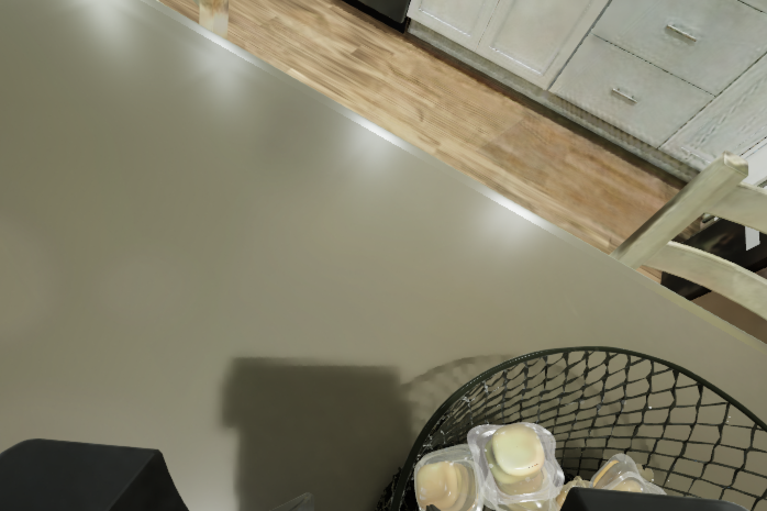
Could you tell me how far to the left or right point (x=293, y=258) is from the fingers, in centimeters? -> left 6.7 cm
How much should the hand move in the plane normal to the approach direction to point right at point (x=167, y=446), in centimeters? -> left 11.4 cm, down 3.3 cm
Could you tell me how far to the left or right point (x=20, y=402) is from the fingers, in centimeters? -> left 19.1 cm
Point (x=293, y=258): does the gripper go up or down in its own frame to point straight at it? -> up
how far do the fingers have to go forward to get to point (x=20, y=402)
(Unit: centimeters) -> 5.1 cm
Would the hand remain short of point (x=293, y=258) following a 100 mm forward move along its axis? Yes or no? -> yes
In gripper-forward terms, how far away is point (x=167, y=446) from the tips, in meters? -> 0.053 m
